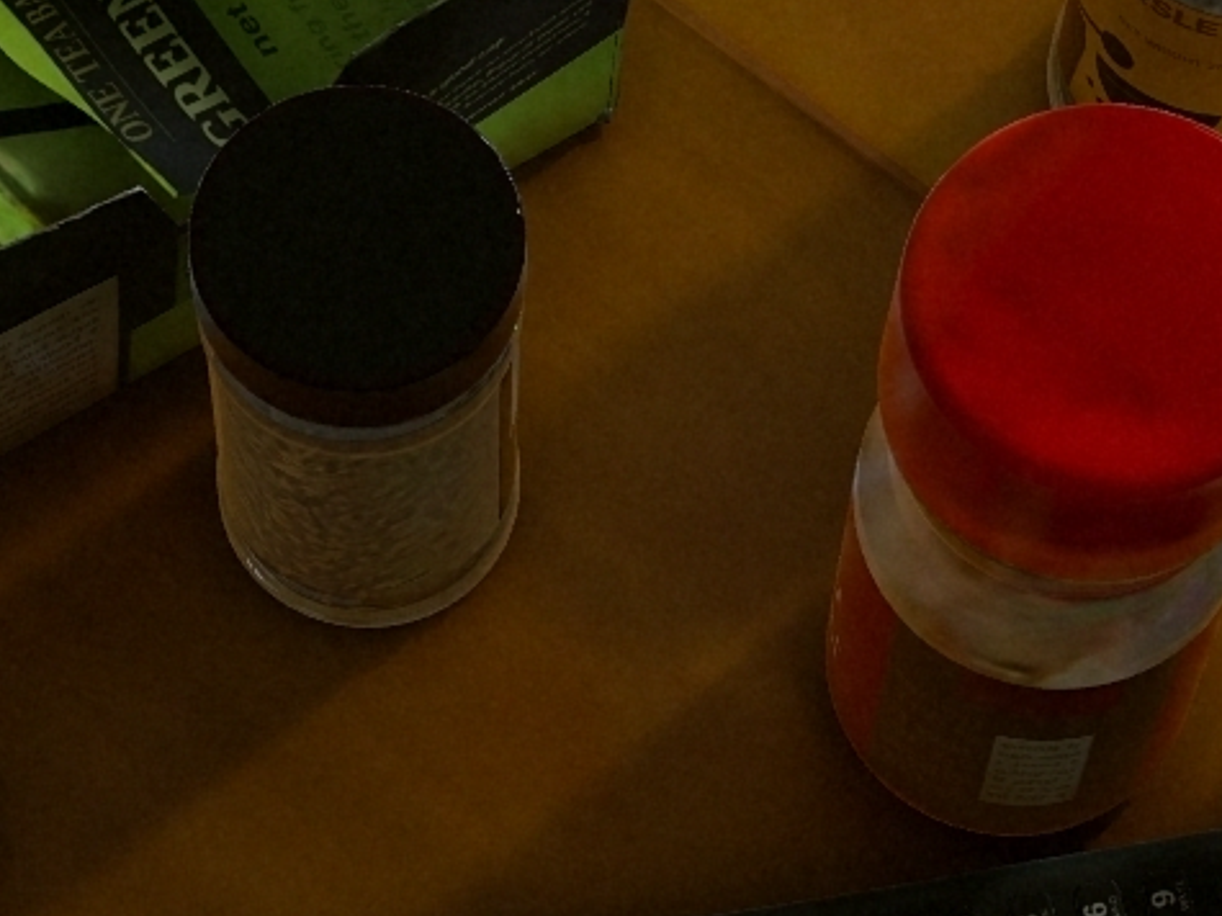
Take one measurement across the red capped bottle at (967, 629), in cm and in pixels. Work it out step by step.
Actual size ≈ 5.2 cm
Edges: (833, 589), (1193, 698)
Size in pixels = √((1193 − 833)² + (698 − 589)²) = 376 px
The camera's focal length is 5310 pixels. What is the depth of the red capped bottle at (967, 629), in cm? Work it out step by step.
Depth = focal length × actual size / size in pixels = 5310 × 5.2 / 376 = 73.4 cm
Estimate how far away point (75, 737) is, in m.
0.767
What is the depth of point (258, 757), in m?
0.766
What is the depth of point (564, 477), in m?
0.783
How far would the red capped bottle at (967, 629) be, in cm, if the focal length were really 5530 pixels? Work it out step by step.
Depth = focal length × actual size / size in pixels = 5530 × 5.2 / 376 = 76.5 cm
